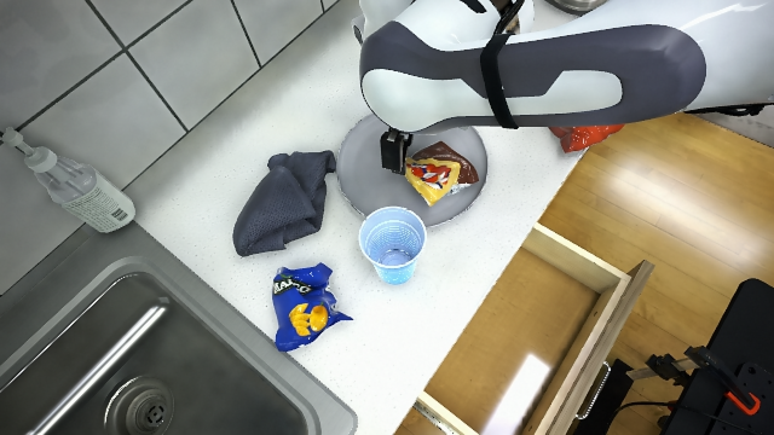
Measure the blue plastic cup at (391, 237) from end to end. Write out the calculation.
True size ≈ 10.2 cm
Opposite edges: (377, 272), (405, 207)
Size in the image = √((405 - 377)² + (272 - 207)²) = 71 px
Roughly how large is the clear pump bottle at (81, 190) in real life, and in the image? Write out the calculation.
True size ≈ 15.0 cm
Opposite edges: (53, 167), (123, 225)
Size in the image = √((123 - 53)² + (225 - 167)²) = 91 px
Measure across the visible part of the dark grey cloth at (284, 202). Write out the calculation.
True size ≈ 12.0 cm
Opposite edges: (251, 195), (323, 212)
Size in the image = √((323 - 251)² + (212 - 195)²) = 74 px
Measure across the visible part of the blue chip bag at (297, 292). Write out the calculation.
True size ≈ 10.7 cm
Opposite edges: (287, 268), (316, 338)
Size in the image = √((316 - 287)² + (338 - 268)²) = 76 px
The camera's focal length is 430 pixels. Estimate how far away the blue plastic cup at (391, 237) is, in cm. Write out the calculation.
Distance = focal length · true size / size in the image = 430 · 10.2 / 71 = 61.8 cm
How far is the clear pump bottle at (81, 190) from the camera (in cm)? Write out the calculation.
Distance = focal length · true size / size in the image = 430 · 15.0 / 91 = 70.9 cm
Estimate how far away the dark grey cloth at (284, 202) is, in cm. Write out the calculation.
Distance = focal length · true size / size in the image = 430 · 12.0 / 74 = 69.7 cm
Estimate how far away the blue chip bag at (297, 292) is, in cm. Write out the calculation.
Distance = focal length · true size / size in the image = 430 · 10.7 / 76 = 60.5 cm
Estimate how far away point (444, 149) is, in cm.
76.0
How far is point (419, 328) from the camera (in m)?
0.639
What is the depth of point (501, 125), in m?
0.318
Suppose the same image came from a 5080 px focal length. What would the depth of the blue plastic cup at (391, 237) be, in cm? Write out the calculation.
Distance = focal length · true size / size in the image = 5080 · 10.2 / 71 = 729.8 cm
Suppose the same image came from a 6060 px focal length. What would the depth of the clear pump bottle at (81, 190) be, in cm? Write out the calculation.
Distance = focal length · true size / size in the image = 6060 · 15.0 / 91 = 998.9 cm
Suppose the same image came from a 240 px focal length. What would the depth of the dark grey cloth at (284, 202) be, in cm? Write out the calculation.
Distance = focal length · true size / size in the image = 240 · 12.0 / 74 = 38.9 cm
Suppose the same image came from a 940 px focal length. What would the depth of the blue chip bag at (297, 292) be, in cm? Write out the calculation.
Distance = focal length · true size / size in the image = 940 · 10.7 / 76 = 132.3 cm
